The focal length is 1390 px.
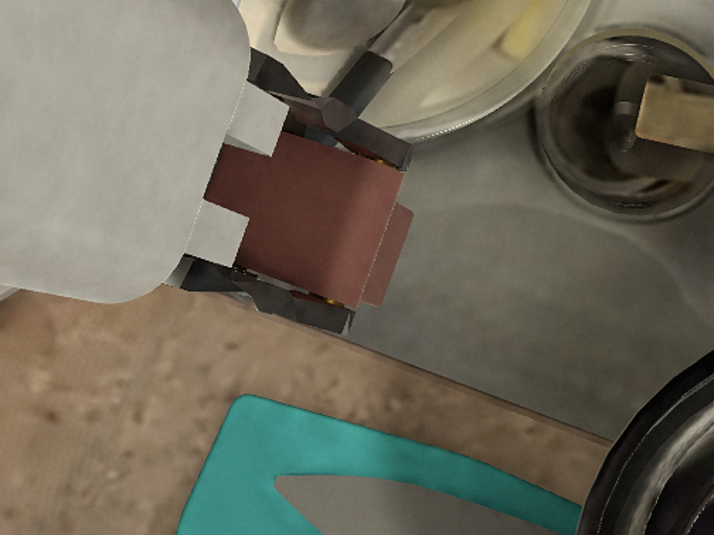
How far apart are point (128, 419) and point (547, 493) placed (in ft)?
0.430

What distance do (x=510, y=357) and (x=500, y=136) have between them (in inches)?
3.84

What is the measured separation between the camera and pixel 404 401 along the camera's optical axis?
1.418ft

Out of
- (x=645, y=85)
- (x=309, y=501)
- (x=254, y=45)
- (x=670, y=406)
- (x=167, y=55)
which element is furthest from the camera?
(x=645, y=85)

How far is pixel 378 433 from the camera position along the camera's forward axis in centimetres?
42.8

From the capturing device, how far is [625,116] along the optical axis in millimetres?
630

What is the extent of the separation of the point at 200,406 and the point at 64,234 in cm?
29.3

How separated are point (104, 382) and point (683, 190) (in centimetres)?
29.1

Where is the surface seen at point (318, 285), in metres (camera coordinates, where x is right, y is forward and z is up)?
(-0.006, 0.212, -0.003)

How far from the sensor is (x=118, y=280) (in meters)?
0.156

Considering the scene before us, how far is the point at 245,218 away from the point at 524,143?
17.10 inches

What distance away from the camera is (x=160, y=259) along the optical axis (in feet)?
0.521

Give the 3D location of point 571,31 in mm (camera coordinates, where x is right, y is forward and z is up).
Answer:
(88, 572, 96)

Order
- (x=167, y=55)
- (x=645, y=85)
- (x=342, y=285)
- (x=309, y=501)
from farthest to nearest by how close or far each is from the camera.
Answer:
(x=645, y=85), (x=309, y=501), (x=342, y=285), (x=167, y=55)

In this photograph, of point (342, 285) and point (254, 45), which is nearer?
point (342, 285)

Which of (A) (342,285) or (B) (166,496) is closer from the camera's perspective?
(A) (342,285)

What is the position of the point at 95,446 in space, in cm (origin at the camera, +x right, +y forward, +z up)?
(-8.0, 42.7, -5.5)

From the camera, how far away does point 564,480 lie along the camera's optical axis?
429 millimetres

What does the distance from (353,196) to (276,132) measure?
0.116 feet

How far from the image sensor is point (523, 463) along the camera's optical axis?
1.410 ft

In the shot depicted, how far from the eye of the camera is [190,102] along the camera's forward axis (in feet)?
0.504

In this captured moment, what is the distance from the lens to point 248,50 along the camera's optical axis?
0.533 ft

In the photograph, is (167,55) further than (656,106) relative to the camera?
No
